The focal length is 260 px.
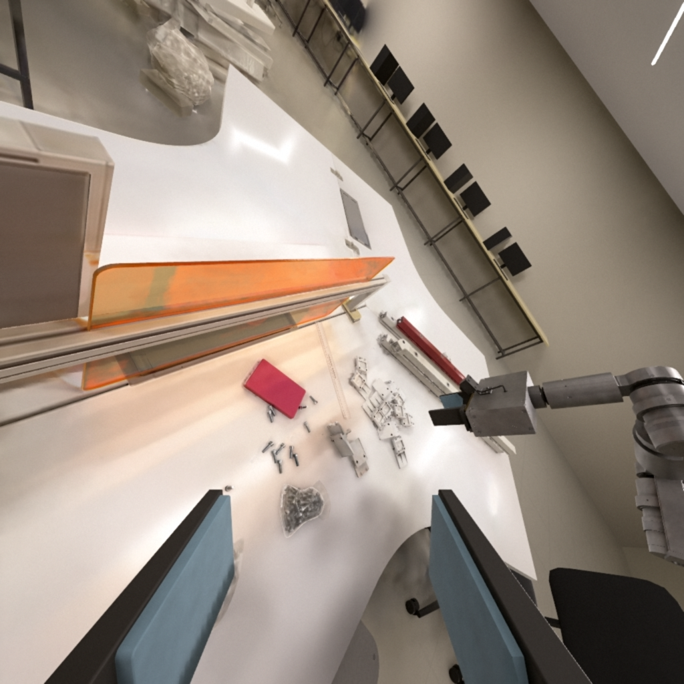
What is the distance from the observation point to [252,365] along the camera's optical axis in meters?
0.59

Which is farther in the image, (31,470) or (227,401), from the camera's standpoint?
(227,401)

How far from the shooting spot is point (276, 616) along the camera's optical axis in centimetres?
42.2

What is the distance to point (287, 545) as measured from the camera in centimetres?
47.9

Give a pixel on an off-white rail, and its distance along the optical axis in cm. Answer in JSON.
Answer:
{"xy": [435, 380], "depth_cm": 103.5}

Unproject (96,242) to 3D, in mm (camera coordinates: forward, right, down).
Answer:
(280, -268, -109)

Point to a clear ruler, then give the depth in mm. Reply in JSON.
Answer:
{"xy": [326, 347], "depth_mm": 785}

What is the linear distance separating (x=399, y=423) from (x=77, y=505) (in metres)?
0.74

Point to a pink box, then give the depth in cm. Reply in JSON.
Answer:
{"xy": [269, 378], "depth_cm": 59.4}

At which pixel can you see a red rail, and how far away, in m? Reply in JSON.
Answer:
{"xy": [436, 357], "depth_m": 1.147}

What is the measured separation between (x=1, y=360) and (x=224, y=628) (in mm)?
450

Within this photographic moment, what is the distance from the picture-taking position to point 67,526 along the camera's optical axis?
323mm

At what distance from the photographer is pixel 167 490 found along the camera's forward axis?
401 millimetres

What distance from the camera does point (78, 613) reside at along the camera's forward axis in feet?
0.99

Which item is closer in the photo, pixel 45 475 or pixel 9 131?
pixel 9 131

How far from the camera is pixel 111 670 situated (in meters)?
0.04

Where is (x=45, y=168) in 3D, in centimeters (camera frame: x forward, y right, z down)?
(19.8, -22.8, -13.3)

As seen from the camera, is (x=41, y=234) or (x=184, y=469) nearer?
(x=41, y=234)

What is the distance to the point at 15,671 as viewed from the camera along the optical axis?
0.26m

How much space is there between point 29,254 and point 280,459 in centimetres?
47.5

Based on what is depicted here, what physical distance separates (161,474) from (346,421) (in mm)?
426
